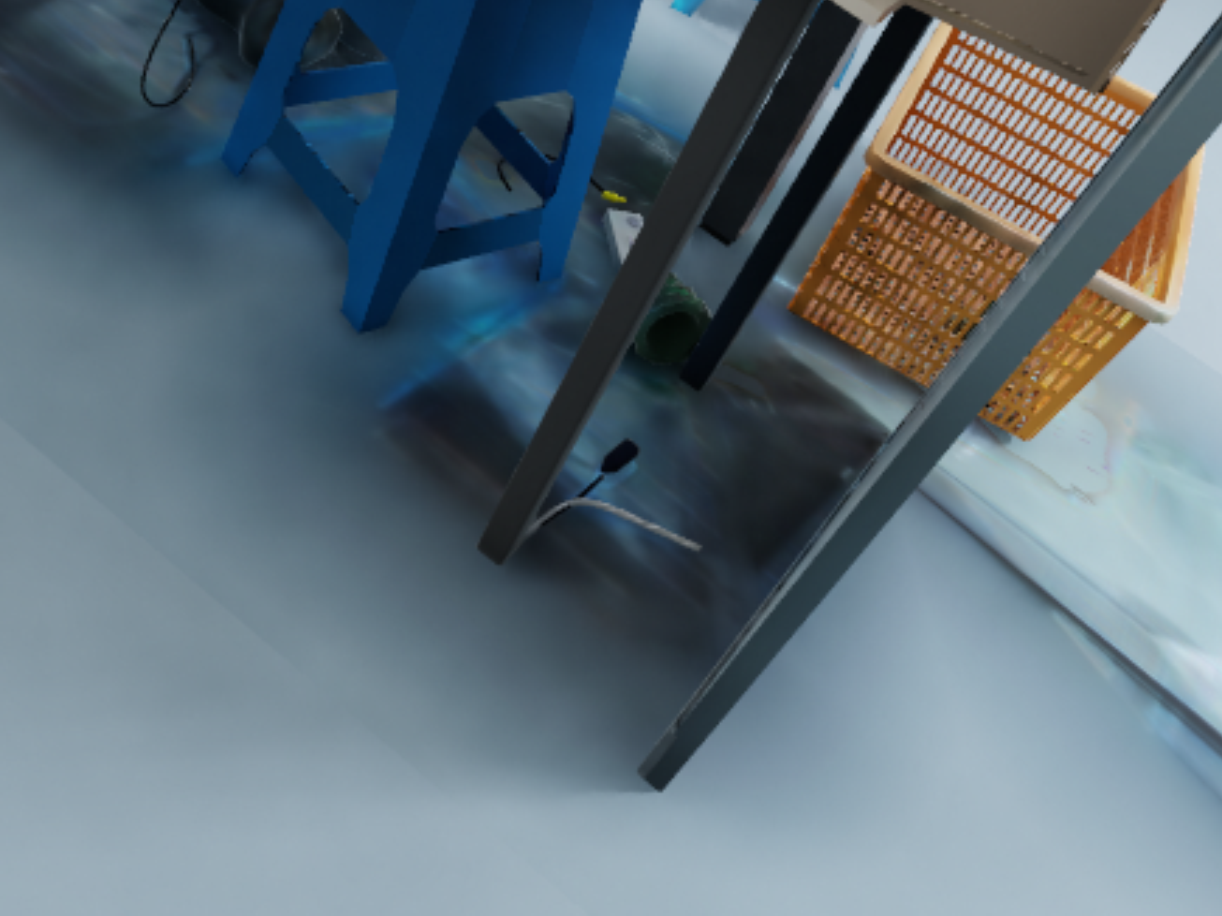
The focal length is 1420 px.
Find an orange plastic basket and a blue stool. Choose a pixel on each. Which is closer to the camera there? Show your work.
Orange plastic basket: pixel (990, 226), depth ≈ 167.4 cm
Blue stool: pixel (464, 18), depth ≈ 138.0 cm
Comparison: 138.0 < 167.4
Answer: blue stool
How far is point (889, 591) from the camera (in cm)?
161.3
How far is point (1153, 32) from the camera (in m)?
3.050
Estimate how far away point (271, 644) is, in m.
1.296
